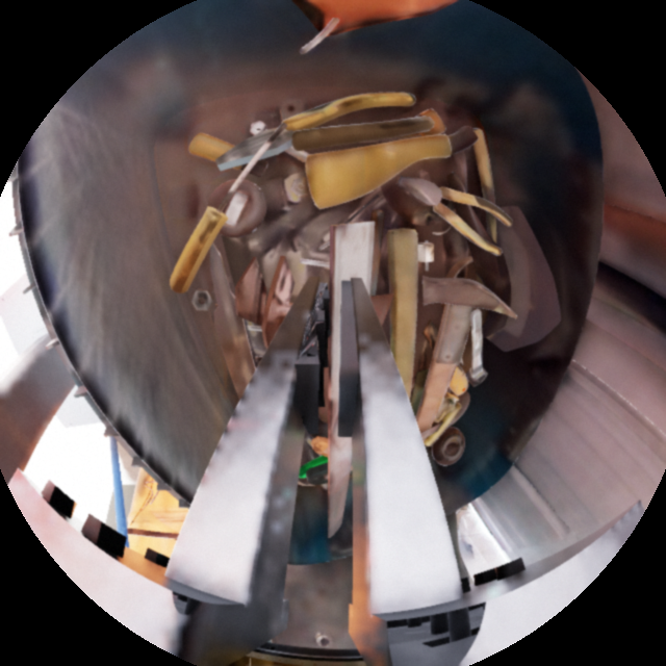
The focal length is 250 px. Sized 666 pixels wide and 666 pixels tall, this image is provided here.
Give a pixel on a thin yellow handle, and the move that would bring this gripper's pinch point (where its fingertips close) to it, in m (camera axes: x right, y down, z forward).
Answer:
[480, 153], offset (0.154, -0.179, 0.094)

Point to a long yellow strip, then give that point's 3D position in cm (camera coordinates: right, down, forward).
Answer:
(407, 255), at (6.7, -6.9, 20.8)

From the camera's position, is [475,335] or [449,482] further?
[449,482]

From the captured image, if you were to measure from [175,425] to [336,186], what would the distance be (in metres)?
0.20

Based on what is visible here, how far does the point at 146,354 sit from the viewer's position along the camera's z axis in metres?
0.12

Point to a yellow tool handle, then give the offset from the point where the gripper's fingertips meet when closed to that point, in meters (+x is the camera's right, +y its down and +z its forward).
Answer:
[332,181], offset (-0.001, -0.099, 0.070)

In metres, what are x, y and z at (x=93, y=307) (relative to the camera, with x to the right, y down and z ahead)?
(-0.108, -0.012, 0.074)

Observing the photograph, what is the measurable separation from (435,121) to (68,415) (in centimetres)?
113.9

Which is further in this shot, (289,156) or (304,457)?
(304,457)

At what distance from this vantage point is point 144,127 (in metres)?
0.10

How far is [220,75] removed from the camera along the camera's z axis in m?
0.10

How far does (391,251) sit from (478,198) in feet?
0.34

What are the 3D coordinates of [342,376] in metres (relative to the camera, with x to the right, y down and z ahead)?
(0.002, 0.007, 0.040)

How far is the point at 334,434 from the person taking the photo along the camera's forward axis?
0.386 ft

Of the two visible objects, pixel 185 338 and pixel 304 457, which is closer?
pixel 185 338

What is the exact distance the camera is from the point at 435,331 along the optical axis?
0.27 metres

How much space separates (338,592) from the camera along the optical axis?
0.23m

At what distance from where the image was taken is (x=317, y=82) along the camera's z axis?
0.435 feet

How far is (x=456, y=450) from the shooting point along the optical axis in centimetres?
36.5

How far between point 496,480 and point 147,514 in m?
1.03
